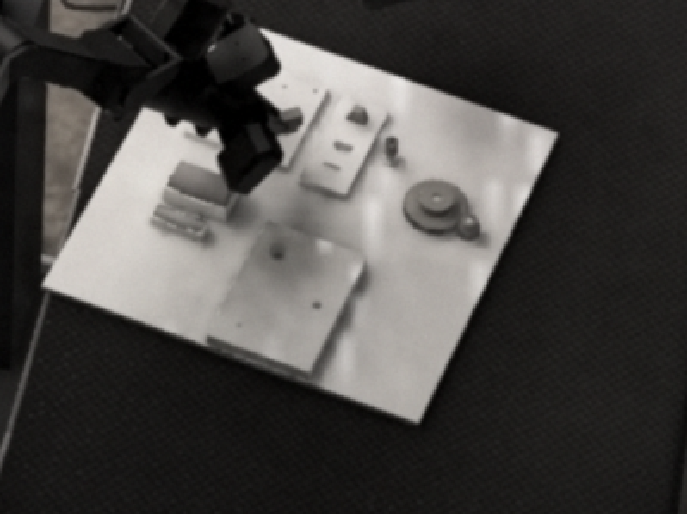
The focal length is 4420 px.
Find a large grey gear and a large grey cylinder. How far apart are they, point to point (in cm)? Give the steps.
Large grey gear: at (439, 220), depth ≈ 426.3 cm
Large grey cylinder: at (193, 177), depth ≈ 423.9 cm
Gap in the image plane ≈ 24.0 cm
Depth gap = 426.3 - 423.9 = 2.4 cm
Total distance = √(gap in the image plane² + depth gap²) = √(24.0² + 2.4²) = 24.1 cm
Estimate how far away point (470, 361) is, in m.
4.179
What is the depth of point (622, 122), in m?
4.387
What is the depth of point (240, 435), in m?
4.097
